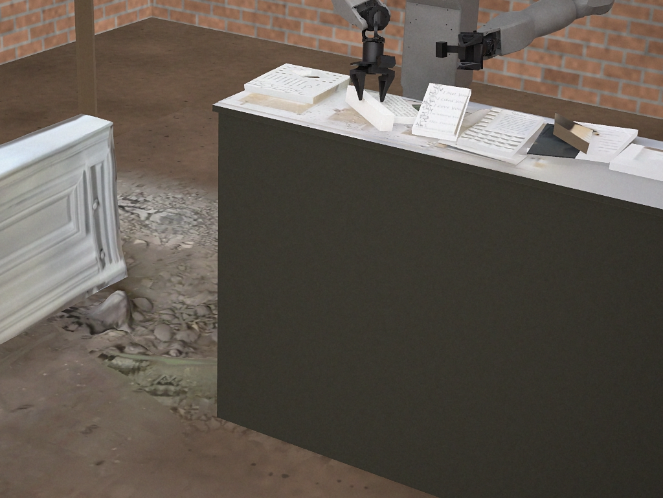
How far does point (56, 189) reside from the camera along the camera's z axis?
420.7 cm

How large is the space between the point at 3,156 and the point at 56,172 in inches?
9.08

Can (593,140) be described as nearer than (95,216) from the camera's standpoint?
Yes

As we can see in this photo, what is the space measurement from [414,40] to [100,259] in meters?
1.323

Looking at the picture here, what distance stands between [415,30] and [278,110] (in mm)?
663

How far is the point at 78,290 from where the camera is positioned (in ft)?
14.350

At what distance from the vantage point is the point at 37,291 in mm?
4219

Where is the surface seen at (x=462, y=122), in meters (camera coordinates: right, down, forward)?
(0.353, -0.339, 3.499)

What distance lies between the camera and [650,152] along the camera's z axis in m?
3.313

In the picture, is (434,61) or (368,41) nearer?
(368,41)

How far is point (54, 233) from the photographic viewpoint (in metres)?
4.264

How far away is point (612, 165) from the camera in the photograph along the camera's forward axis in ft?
10.625

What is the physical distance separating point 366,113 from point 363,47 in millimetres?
179

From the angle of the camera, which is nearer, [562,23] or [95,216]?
[562,23]

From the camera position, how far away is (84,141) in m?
4.242

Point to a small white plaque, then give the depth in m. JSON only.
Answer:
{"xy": [434, 122], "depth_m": 3.394}

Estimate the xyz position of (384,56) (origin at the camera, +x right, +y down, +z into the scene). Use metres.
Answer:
(0.140, -0.507, 3.421)

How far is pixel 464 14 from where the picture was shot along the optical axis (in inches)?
154.61
